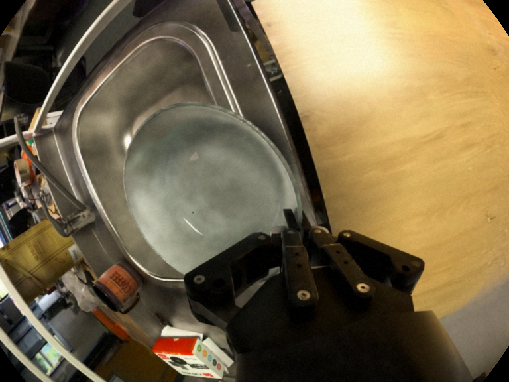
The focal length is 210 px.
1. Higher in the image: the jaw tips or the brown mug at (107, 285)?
The jaw tips
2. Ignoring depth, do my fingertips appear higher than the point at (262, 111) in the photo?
No
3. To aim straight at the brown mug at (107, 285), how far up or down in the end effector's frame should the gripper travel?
Down by 0.229m
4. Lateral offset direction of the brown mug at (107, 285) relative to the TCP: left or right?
Left
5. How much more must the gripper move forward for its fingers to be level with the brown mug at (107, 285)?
About 0.108m
